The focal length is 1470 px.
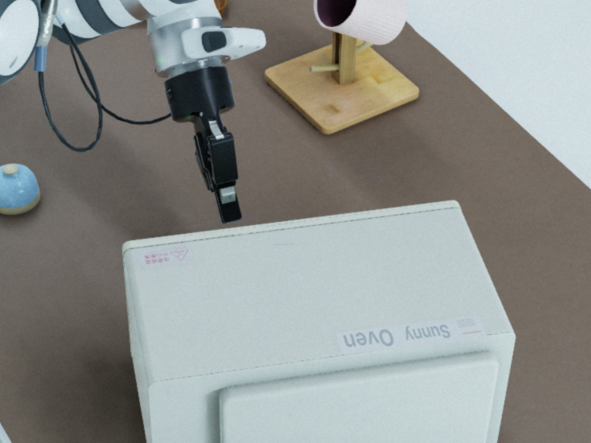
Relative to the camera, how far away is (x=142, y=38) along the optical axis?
210.8 centimetres

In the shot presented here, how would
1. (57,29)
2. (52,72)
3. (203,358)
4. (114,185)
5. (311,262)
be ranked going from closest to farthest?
(203,358), (311,262), (57,29), (114,185), (52,72)

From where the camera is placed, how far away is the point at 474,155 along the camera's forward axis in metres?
1.926

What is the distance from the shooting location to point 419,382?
1.403 meters

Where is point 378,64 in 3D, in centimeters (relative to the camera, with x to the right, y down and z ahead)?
(11.5, -22.0, 205.3)

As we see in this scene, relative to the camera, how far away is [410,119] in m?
1.980

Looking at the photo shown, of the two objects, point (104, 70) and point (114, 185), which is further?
point (104, 70)

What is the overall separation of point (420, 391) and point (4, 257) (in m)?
0.603

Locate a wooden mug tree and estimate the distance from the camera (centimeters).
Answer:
(357, 88), 201.0 centimeters

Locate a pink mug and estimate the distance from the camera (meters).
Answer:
[372, 19], 1.856 meters

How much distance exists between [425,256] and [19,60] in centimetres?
47.4

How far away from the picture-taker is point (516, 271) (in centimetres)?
176.7

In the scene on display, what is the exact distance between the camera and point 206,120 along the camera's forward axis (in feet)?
5.396

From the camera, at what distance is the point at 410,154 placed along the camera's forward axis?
1.926 metres

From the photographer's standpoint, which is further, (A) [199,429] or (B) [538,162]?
(B) [538,162]

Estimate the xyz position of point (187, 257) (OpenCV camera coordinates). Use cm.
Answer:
(-10.9, 3.6, 147.7)

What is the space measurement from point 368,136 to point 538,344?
415mm

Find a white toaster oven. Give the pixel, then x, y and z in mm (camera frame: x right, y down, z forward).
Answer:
(414, 367), at (114, 139, 1398)

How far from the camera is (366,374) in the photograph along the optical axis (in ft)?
4.560

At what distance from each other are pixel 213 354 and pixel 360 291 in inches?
6.53
